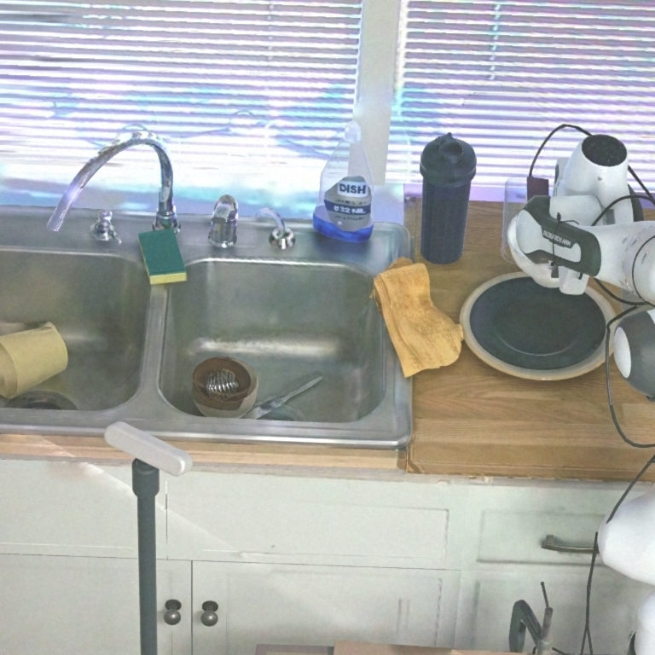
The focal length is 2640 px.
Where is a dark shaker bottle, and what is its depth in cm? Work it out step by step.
Position in the image: (441, 207)
Edge pixels: (421, 220), (466, 223)
Apparent size = √((466 - 421)² + (223 - 220)²) = 45 px
Actual size ≈ 7.5 cm
Depth = focal length × actual size / apparent size = 2640 × 7.5 / 45 = 440.0 cm
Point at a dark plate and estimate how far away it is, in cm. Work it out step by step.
Position in the image: (564, 333)
Edge pixels: (472, 306), (601, 343)
Apparent size = √((601 - 472)² + (343 - 306)²) = 134 px
Actual size ≈ 22.0 cm
Depth = focal length × actual size / apparent size = 2640 × 22.0 / 134 = 433.4 cm
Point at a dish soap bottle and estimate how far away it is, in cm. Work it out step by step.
Position in the image: (342, 211)
Edge pixels: (319, 189), (373, 190)
Apparent size = √((373 - 319)² + (190 - 189)²) = 54 px
Actual size ≈ 9.3 cm
Depth = focal length × actual size / apparent size = 2640 × 9.3 / 54 = 454.7 cm
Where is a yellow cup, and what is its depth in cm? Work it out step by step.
Position in the image: (42, 347)
Edge pixels: (24, 330), (36, 385)
Apparent size = √((36 - 24)² + (385 - 330)²) = 56 px
Actual size ≈ 9.3 cm
Depth = focal length × actual size / apparent size = 2640 × 9.3 / 56 = 438.4 cm
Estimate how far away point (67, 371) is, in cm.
447.2
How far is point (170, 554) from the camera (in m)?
4.20
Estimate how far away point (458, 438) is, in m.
4.12
